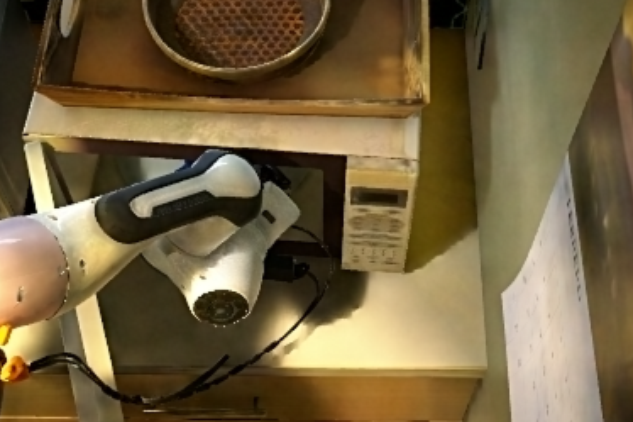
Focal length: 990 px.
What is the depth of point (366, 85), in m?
1.329
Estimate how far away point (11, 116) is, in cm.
148.8
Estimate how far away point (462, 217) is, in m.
1.588
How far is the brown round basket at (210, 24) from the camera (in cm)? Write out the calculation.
Actual size ≈ 24.8 cm
Edge pixels: (144, 16), (327, 16)
Size in the image = 327 − 144 = 183 px
Distance from the camera = focal length × actual size / size in the image = 990 × 24.8 / 183 = 134.2 cm
